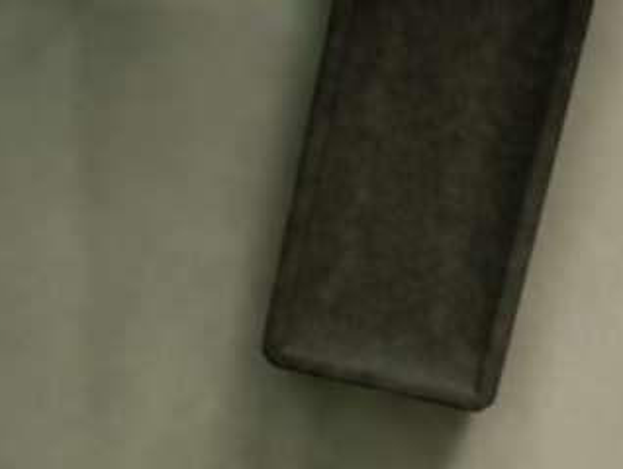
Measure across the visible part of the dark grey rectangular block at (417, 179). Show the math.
Actual size ≈ 4.8 cm
Edges: (301, 153), (542, 208)
Apparent size = √((542 - 301)² + (208 - 153)²) = 247 px
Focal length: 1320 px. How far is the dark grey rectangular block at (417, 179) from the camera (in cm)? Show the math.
Distance from the camera = focal length · actual size / apparent size = 1320 · 4.8 / 247 = 25.7 cm
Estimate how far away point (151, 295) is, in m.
0.296
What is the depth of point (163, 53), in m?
0.286
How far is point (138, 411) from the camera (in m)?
0.302
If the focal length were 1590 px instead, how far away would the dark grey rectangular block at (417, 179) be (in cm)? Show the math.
Distance from the camera = focal length · actual size / apparent size = 1590 · 4.8 / 247 = 30.9 cm
